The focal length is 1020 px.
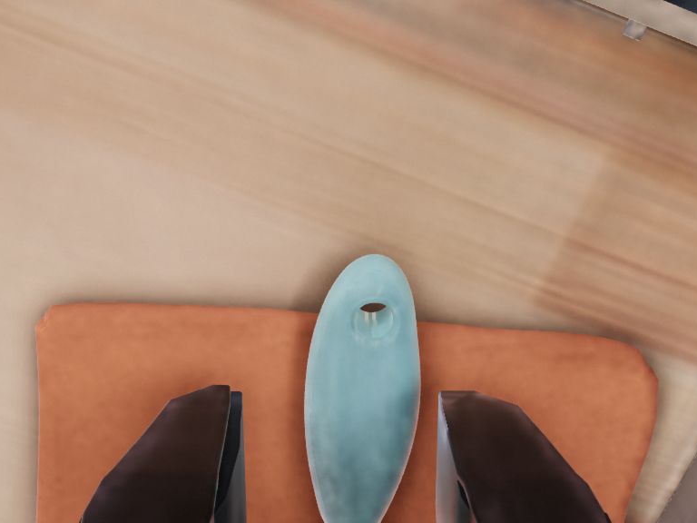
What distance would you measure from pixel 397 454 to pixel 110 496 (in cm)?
5.8

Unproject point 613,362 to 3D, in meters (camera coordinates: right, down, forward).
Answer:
(0.046, 0.018, 0.177)

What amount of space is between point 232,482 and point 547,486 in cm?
4.1

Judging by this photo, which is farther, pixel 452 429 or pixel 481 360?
pixel 481 360

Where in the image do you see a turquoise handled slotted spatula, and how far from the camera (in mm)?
(354, 395), 165 mm

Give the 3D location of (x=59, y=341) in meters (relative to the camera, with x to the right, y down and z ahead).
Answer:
(-0.049, 0.014, 0.174)

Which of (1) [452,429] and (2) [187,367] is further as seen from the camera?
(2) [187,367]

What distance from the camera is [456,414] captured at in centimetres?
14.9

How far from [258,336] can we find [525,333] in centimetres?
4.6

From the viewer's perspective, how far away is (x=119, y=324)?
174 millimetres

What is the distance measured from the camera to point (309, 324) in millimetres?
175

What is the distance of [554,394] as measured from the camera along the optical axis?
179mm

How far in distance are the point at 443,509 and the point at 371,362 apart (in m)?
0.03

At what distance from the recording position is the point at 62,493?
0.598 ft

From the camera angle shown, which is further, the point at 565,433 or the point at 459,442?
the point at 565,433

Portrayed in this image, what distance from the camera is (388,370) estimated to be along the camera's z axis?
0.16 m

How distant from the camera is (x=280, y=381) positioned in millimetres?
178

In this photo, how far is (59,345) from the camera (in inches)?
6.86
